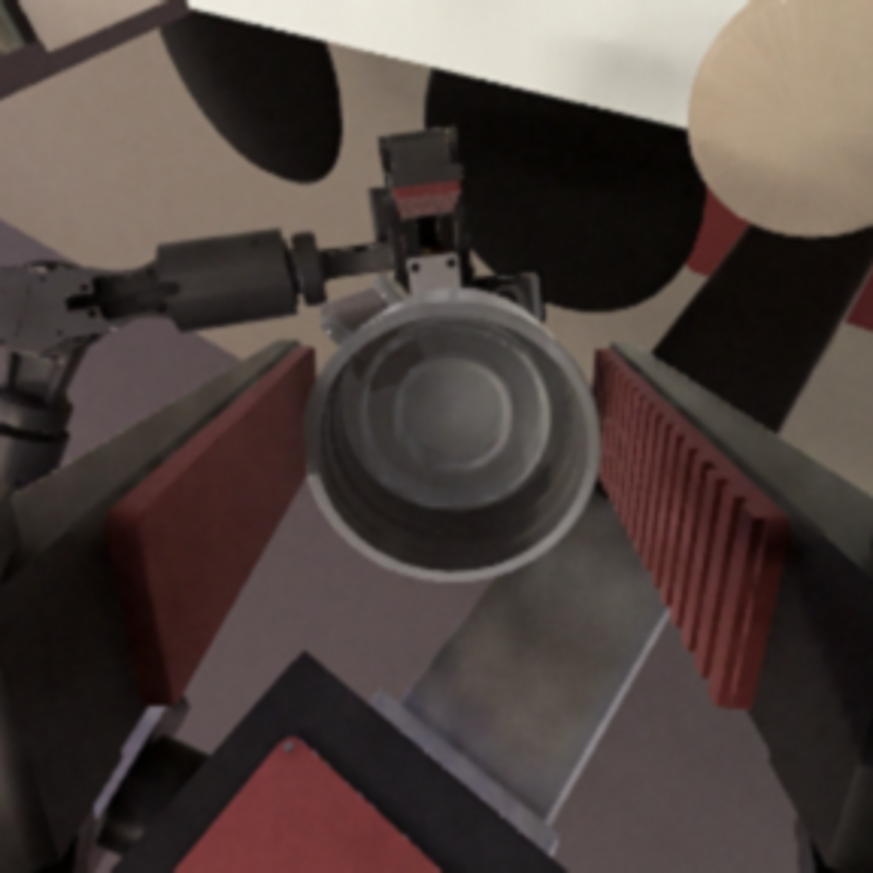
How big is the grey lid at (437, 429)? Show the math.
Physical span ≈ 5.2 cm
Edge pixels: (306, 411), (599, 452)
Span in the image = √((599 − 306)² + (452 − 411)²) = 296 px
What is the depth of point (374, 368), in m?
0.12
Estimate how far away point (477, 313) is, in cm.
10.3
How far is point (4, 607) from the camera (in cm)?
4.2
